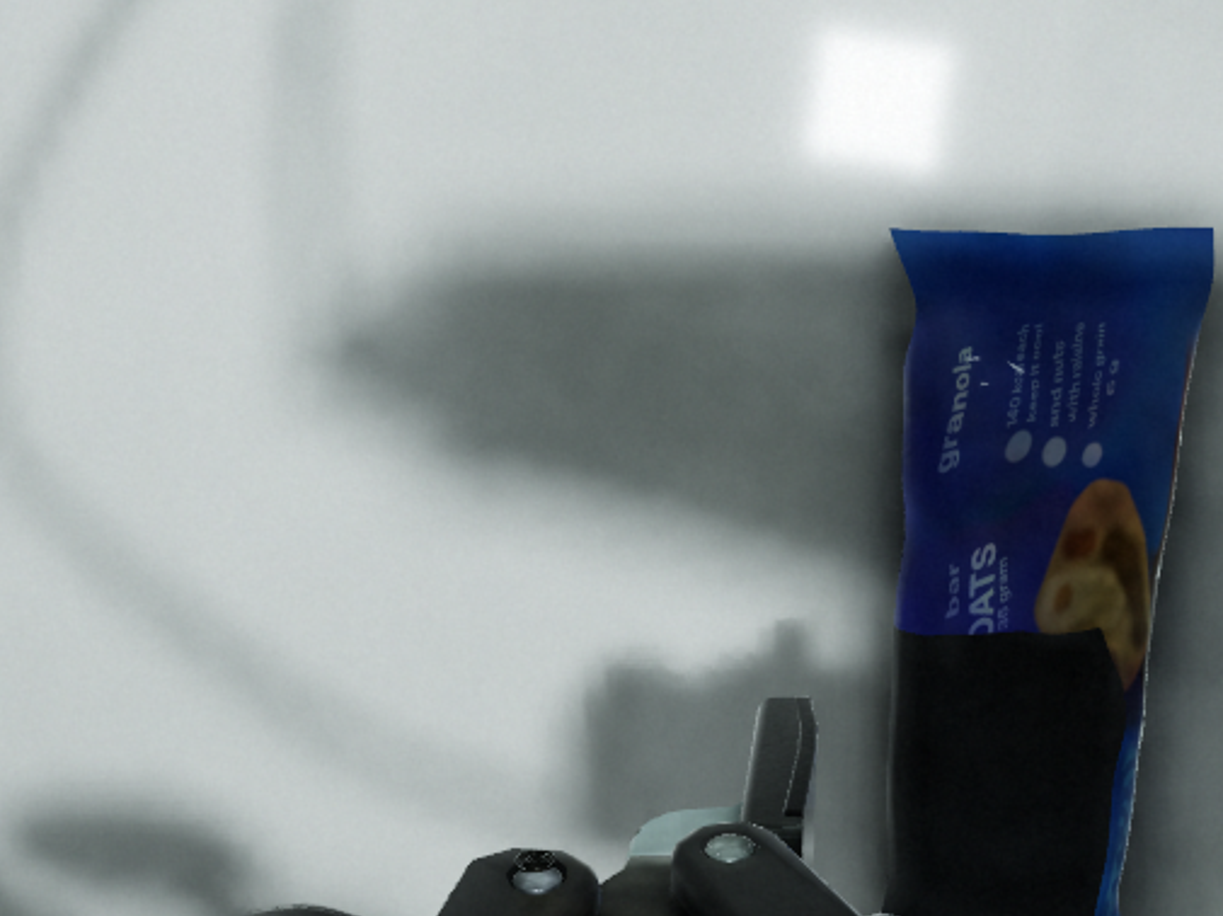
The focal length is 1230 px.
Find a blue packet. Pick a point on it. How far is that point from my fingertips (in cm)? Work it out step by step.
Where the fingertips would meet: at (1052, 742), depth ≈ 17.0 cm
Blue packet: at (1064, 437), depth ≈ 18.8 cm
Ahead = object depth - fingertip depth = 18.8 - 17.0 = 1.8 cm
Right of the fingertips ≈ 0.6 cm
Down from the fingertips ≈ -4.6 cm
Distance = sqrt(ahead^2 + right^2 + down^2) = sqrt(1.8^2 + 0.6^2 + (-4.6)^2) = 5.0 cm
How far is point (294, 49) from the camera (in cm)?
18.3
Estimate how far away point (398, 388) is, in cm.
20.3
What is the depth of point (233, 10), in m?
0.180
